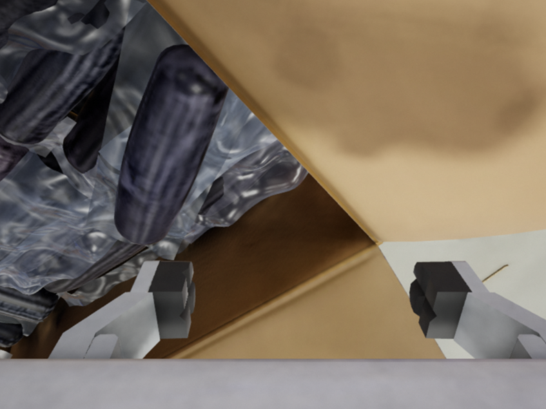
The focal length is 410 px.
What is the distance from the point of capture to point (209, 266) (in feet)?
1.09

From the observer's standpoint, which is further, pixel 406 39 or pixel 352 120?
pixel 352 120

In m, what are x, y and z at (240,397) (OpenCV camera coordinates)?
(-0.006, 0.034, 0.073)

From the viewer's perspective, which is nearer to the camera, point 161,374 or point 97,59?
point 161,374

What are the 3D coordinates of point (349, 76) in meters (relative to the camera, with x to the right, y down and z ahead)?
(0.025, -0.043, 0.139)

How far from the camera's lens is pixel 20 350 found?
45.1 centimetres

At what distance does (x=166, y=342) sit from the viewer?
31.6cm

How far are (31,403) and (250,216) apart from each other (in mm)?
265

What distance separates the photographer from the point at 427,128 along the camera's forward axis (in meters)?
0.15

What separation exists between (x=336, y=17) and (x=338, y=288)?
0.578ft

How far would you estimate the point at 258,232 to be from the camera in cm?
31.8

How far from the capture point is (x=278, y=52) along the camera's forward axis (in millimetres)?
137

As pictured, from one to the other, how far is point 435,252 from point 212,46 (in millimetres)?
556

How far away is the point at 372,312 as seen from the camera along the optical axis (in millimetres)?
252

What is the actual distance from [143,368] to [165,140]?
0.559ft

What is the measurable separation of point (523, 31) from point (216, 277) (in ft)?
0.84

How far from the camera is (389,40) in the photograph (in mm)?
124

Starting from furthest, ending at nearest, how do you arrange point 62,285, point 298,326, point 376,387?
point 62,285
point 298,326
point 376,387

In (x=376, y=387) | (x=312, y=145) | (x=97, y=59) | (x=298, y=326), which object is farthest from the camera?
(x=298, y=326)

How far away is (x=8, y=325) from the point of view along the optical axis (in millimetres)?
424

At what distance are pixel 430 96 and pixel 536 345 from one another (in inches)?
3.20

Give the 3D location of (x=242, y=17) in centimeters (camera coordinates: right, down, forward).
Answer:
(-1.0, -5.8, 12.8)

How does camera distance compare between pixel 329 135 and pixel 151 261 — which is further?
pixel 329 135
